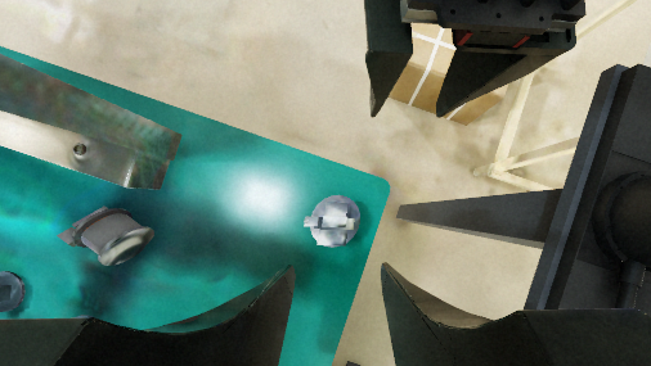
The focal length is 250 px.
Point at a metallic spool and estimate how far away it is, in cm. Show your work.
Location: (333, 216)
Edge pixels: (316, 240), (354, 202)
Apparent size = √((354 - 316)² + (240 - 202)²) = 54 px
Actual size ≈ 3.5 cm
Depth = focal length × actual size / apparent size = 250 × 3.5 / 54 = 16.2 cm
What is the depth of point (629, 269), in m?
0.161
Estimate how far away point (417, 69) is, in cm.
73.3
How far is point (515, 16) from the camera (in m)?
0.100
